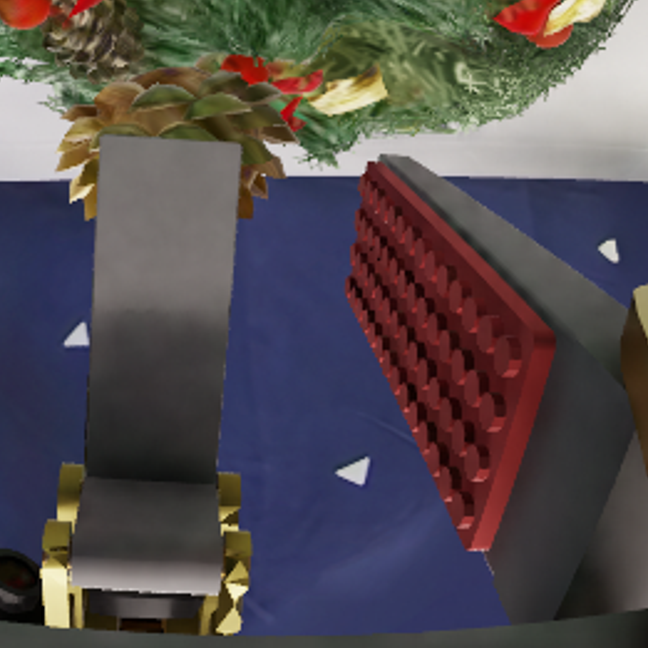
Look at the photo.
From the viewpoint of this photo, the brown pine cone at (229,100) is 4.9 in away.
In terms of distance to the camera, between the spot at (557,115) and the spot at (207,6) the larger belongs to the spot at (557,115).
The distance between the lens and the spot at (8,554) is 6.6 in.
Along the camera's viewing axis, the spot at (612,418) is 1.9 in out.
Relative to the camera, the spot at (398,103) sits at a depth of 13.7 in.
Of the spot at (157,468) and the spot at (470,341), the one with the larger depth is the spot at (157,468).
